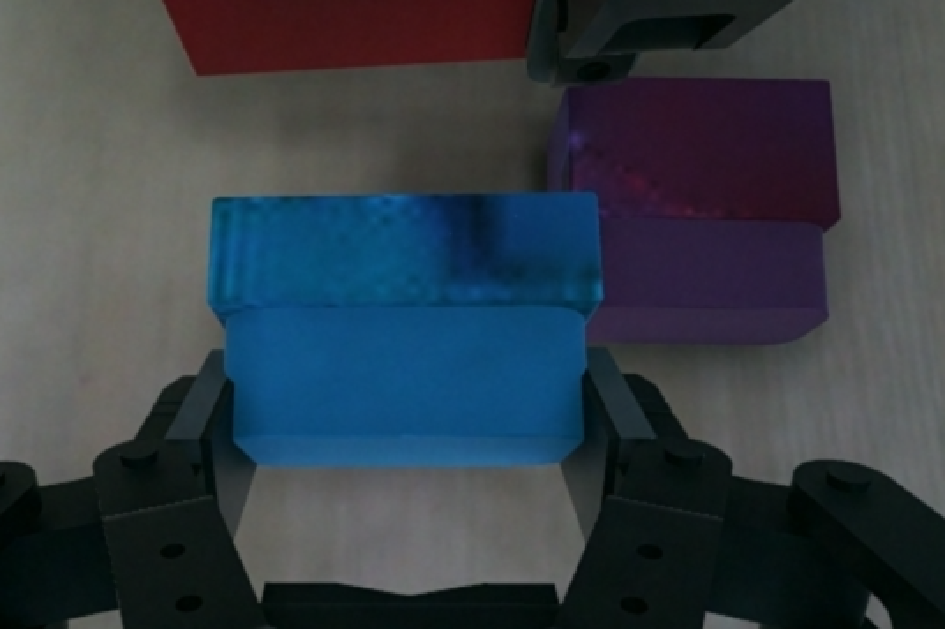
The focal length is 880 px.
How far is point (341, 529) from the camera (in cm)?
22.0
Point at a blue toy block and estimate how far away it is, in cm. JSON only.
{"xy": [438, 342], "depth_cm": 13.8}
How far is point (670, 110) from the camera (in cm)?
20.7
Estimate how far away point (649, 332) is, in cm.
21.7
